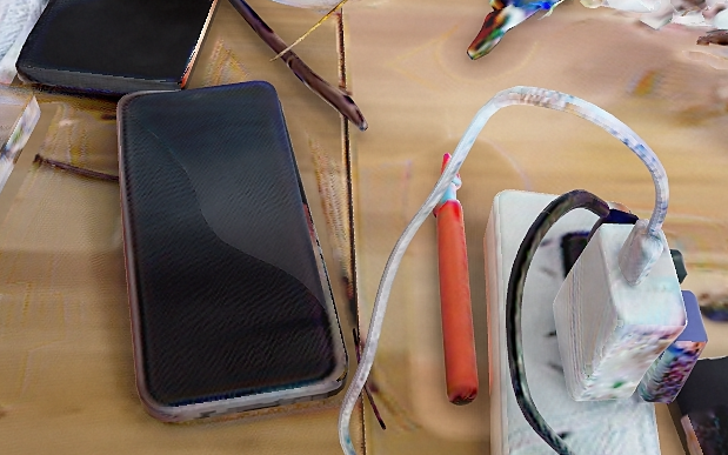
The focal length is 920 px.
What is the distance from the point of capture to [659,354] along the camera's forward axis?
0.300m

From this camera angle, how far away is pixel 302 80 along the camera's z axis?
44.3 centimetres

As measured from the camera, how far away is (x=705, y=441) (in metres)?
0.341

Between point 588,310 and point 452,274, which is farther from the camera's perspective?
point 452,274

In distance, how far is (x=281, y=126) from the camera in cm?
41.7

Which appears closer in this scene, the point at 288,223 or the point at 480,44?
the point at 288,223

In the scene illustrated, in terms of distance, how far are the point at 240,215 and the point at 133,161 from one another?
54mm

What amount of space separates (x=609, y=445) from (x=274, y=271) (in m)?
0.146

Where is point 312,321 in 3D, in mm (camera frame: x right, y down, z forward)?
(-20, 37, 362)

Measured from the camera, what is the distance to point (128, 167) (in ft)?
1.299

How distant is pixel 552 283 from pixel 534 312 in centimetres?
1.6

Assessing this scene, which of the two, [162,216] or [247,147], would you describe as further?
[247,147]

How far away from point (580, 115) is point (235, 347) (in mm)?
177

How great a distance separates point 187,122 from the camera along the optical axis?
41.4cm

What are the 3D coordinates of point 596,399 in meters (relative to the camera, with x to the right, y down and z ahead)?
(0.082, 0.060, 0.322)

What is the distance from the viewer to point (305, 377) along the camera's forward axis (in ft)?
1.141

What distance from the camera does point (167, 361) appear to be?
34.6 centimetres
